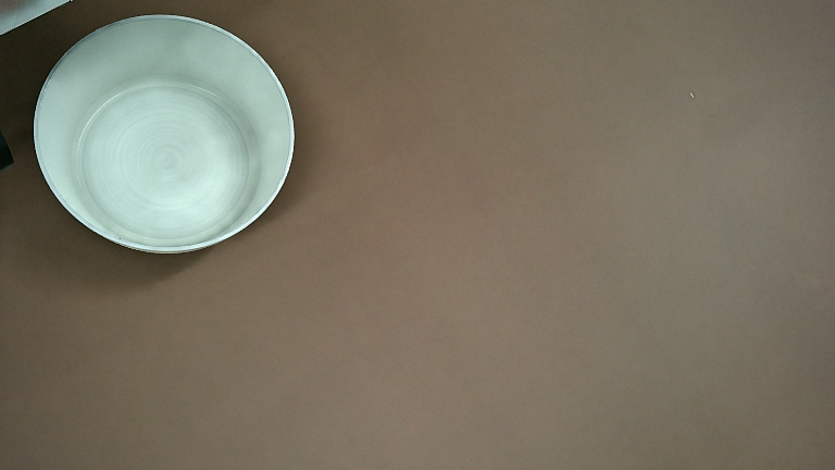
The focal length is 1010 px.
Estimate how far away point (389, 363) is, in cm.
52.0
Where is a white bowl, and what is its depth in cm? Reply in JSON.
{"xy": [207, 144], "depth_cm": 52.4}
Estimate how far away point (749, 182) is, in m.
0.603
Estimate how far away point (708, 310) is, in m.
0.573
